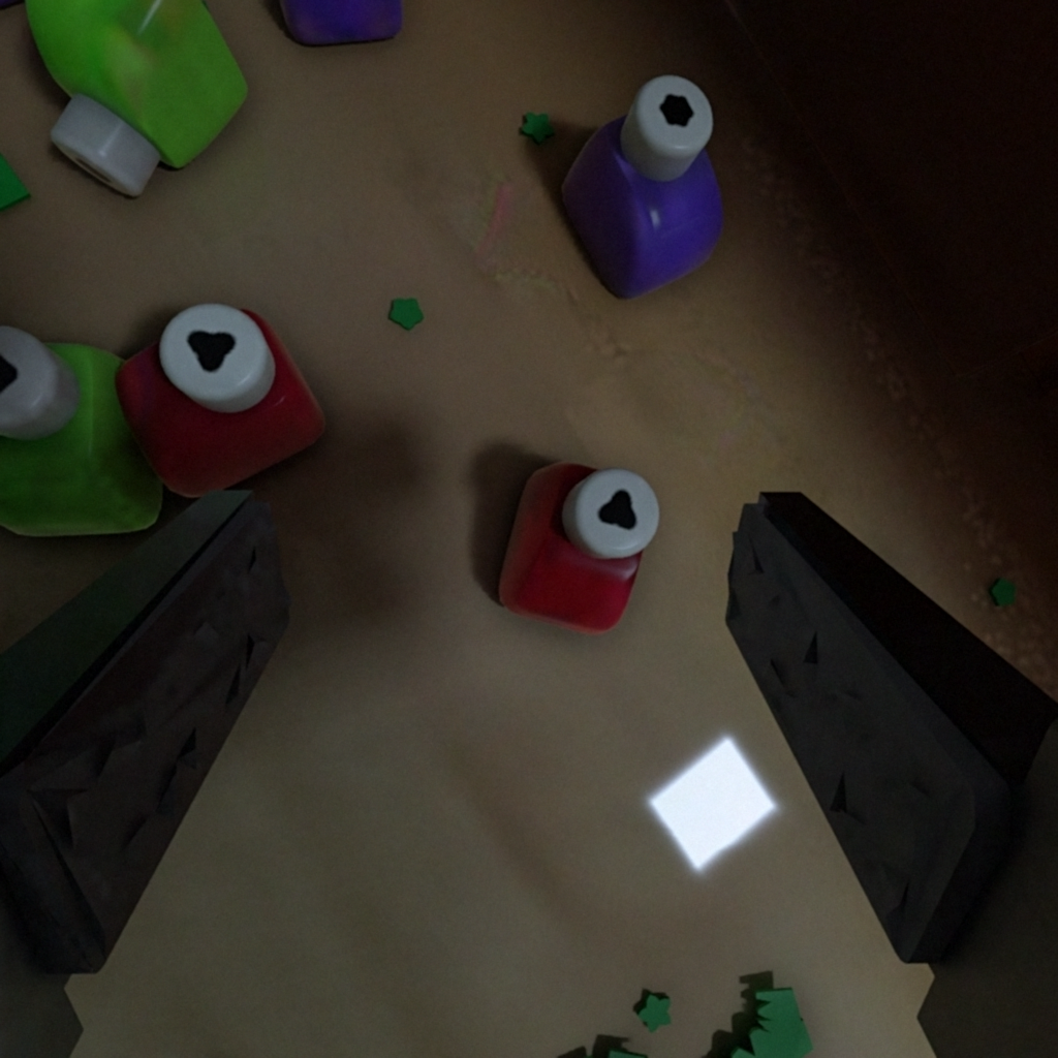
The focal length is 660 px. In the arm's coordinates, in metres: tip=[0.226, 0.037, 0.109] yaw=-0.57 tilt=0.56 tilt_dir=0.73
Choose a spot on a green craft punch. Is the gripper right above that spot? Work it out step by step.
Green craft punch: at (170, 55)
Spot straight below the gripper: (457, 575)
Gap right in the picture ≈ -0.050 m
Gap up in the picture ≈ 0.086 m
Picture right, in the arm's axes = (cos(yaw), sin(yaw)) = (cos(-0.57), sin(-0.57)) = (0.842, -0.540)
Picture up, in the arm's axes = (-sin(yaw), cos(yaw)) = (0.540, 0.842)
Move = gap right · picture right + gap up · picture up = -0.050 · (0.842, -0.540) + 0.086 · (0.540, 0.842) = (0.004, 0.099) m
New position = tip + move = (0.226, 0.037) + (0.004, 0.099) = (0.230, 0.136) m
Length of the move = √(0.004² + 0.099²) = 0.099 m
Lined up (within 0.02 m)? 0.099 ≥ 0.02, so no
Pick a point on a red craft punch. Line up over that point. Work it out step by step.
Red craft punch: at (240, 385)
Spot straight below the gripper: (457, 575)
Gap right in the picture ≈ -0.036 m
Gap up in the picture ≈ 0.028 m
Picture right, in the arm's axes = (cos(yaw), sin(yaw)) = (cos(-0.57), sin(-0.57)) = (0.842, -0.540)
Picture up, in the arm's axes = (-sin(yaw), cos(yaw)) = (0.540, 0.842)
Move = gap right · picture right + gap up · picture up = -0.036 · (0.842, -0.540) + 0.028 · (0.540, 0.842) = (-0.015, 0.043) m
New position = tip + move = (0.226, 0.037) + (-0.015, 0.043) = (0.211, 0.080) m
Length of the move = √((-0.015)² + 0.043²) = 0.046 m
Lined up already (within 0.02 m)? 0.046 ≥ 0.02, so no
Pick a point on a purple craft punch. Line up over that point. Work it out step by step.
Purple craft punch: at (642, 187)
Spot straight below the gripper: (457, 575)
Gap right in the picture ≈ 0.034 m
Gap up in the picture ≈ 0.074 m
Picture right, in the arm's axes = (cos(yaw), sin(yaw)) = (cos(-0.57), sin(-0.57)) = (0.842, -0.540)
Picture up, in the arm's axes = (-sin(yaw), cos(yaw)) = (0.540, 0.842)
Move = gap right · picture right + gap up · picture up = 0.034 · (0.842, -0.540) + 0.074 · (0.540, 0.842) = (0.069, 0.044) m
New position = tip + move = (0.226, 0.037) + (0.069, 0.044) = (0.295, 0.081) m
Length of the move = √(0.069² + 0.044²) = 0.082 m
Lined up already (within 0.02 m)? 0.082 ≥ 0.02, so no
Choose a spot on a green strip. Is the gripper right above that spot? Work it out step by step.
Green strip: at (779, 1044)
Spot straight below the gripper: (457, 575)
Gap right in the picture ≈ 0.065 m
Gap up in the picture ≈ -0.096 m
Picture right, in the arm's axes = (cos(yaw), sin(yaw)) = (cos(-0.57), sin(-0.57)) = (0.842, -0.540)
Picture up, in the arm's axes = (-sin(yaw), cos(yaw)) = (0.540, 0.842)
Move = gap right · picture right + gap up · picture up = 0.065 · (0.842, -0.540) + (-0.096) · (0.540, 0.842) = (0.003, -0.116) m
New position = tip + move = (0.226, 0.037) + (0.003, -0.116) = (0.229, -0.079) m
Length of the move = √(0.003² + (-0.116)²) = 0.116 m
Lined up (within 0.02 m)? 0.116 ≥ 0.02, so no
